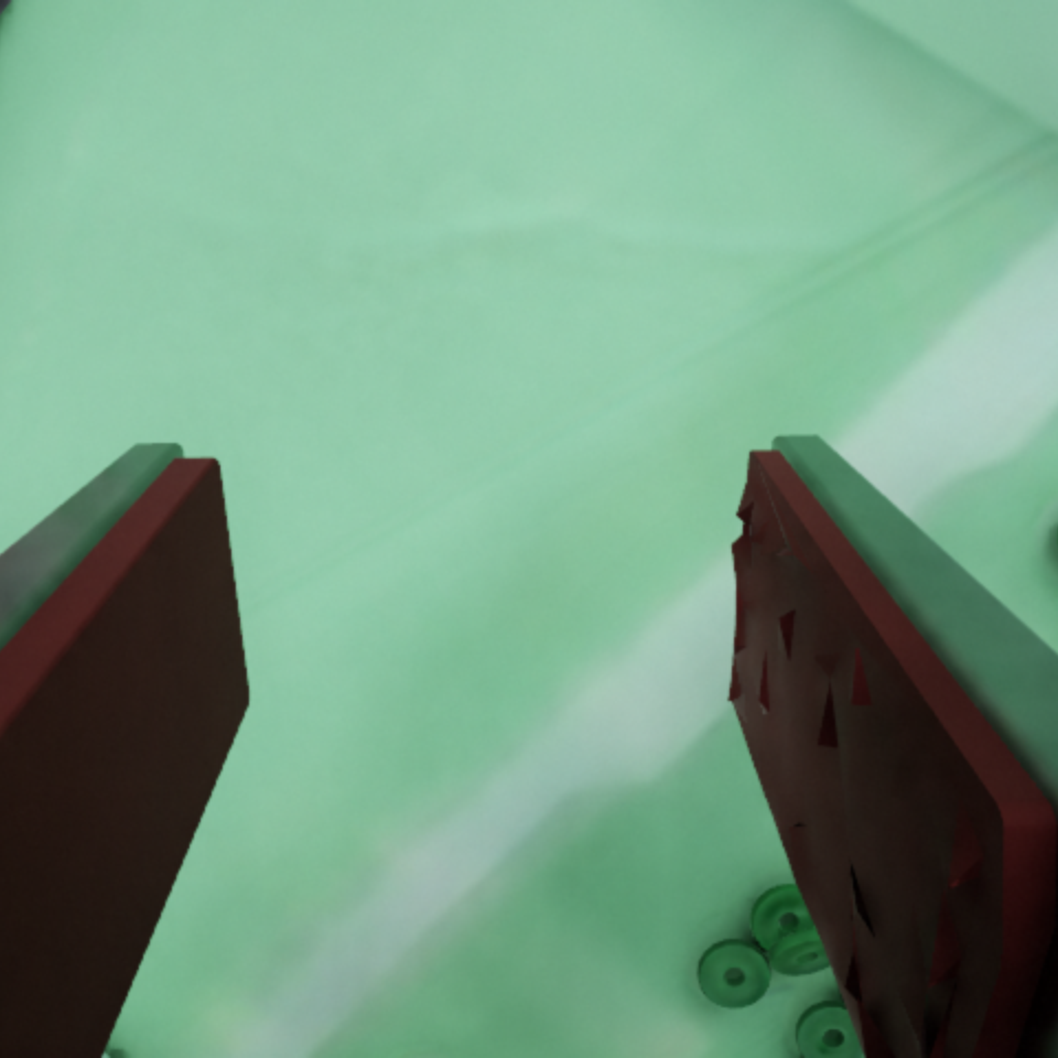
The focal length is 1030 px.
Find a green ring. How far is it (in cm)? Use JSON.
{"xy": [708, 984], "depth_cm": 14.4}
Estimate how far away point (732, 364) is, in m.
0.130
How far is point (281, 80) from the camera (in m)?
0.125
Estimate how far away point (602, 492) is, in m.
0.134
